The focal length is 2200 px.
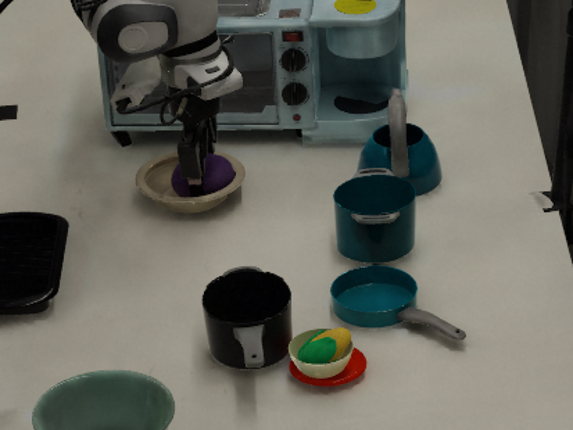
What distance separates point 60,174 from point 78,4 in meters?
0.360

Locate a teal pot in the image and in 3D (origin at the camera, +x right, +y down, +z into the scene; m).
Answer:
(361, 232), at (0.101, 0.023, 2.967)

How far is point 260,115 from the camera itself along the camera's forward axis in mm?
3280

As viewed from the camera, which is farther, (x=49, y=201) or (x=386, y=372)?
(x=49, y=201)

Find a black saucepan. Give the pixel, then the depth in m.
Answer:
(231,311), 2.848 m

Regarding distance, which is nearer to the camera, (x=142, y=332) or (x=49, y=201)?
(x=142, y=332)

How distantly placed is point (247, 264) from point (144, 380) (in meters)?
0.426

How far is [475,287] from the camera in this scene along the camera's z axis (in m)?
2.928

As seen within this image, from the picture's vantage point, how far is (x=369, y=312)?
2.838m

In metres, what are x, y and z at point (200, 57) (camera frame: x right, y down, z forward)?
(-0.118, -0.215, 3.019)

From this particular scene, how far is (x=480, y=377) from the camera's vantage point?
2742 mm

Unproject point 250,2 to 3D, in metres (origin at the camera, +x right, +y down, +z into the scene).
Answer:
(-0.054, -0.318, 3.294)

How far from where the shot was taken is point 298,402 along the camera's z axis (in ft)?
8.904

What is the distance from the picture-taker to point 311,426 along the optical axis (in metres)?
2.669

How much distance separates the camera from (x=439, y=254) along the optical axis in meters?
3.007

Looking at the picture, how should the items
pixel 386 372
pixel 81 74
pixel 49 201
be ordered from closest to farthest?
1. pixel 386 372
2. pixel 49 201
3. pixel 81 74

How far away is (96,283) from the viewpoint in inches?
117.54

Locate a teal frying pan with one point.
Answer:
(389, 298)

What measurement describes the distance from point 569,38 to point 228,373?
0.671 metres

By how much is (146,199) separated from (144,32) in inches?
12.37
